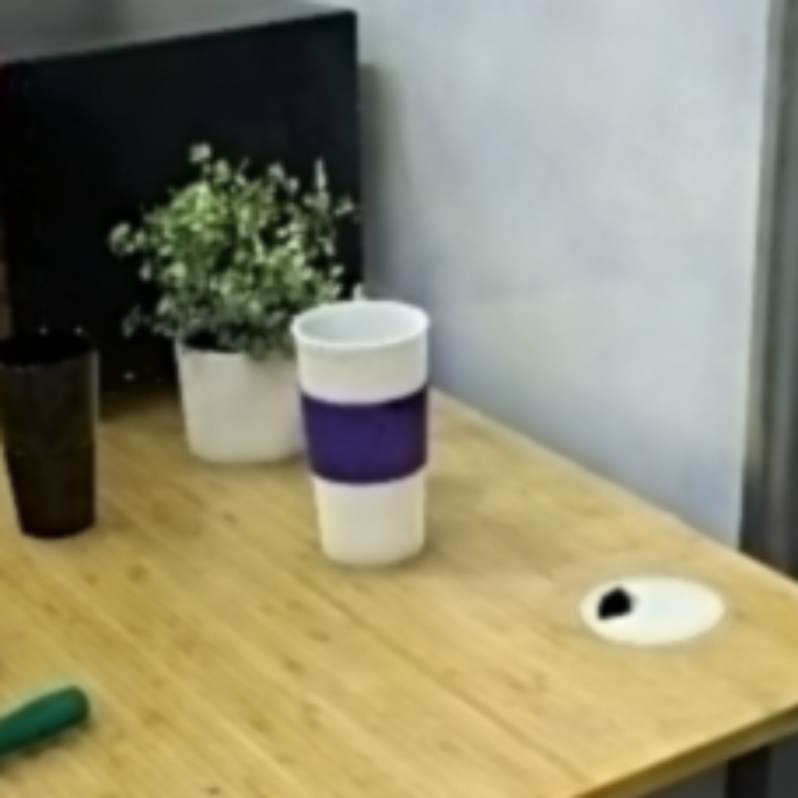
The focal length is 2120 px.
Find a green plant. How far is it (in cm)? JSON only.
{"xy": [225, 407], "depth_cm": 154.5}
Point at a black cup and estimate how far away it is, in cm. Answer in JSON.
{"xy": [61, 435], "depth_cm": 141.7}
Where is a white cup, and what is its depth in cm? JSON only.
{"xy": [348, 397], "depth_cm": 135.0}
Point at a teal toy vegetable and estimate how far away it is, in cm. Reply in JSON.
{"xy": [40, 729], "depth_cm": 118.7}
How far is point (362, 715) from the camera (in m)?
1.222
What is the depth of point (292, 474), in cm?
155.0
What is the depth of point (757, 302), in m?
1.444
